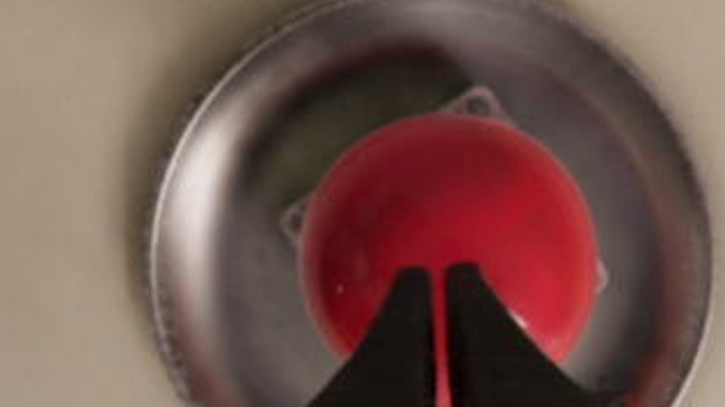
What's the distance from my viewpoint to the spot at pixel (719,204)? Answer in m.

Around 0.214 m

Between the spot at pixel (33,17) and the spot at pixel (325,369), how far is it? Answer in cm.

Around 16.9 cm

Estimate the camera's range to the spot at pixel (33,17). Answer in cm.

Around 23.4 cm

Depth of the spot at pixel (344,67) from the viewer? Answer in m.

Around 0.220 m

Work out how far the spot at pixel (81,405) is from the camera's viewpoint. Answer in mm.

Around 249 mm

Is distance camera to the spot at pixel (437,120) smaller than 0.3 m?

Yes

